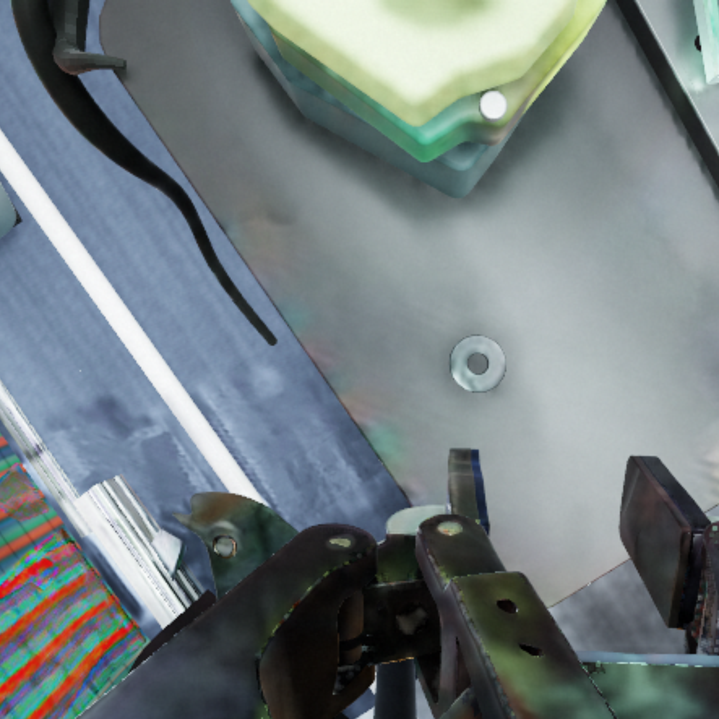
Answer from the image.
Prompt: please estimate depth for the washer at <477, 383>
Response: The estimated depth of the washer at <477, 383> from the camera is 237 mm.

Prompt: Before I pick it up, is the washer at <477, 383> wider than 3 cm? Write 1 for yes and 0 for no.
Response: 0

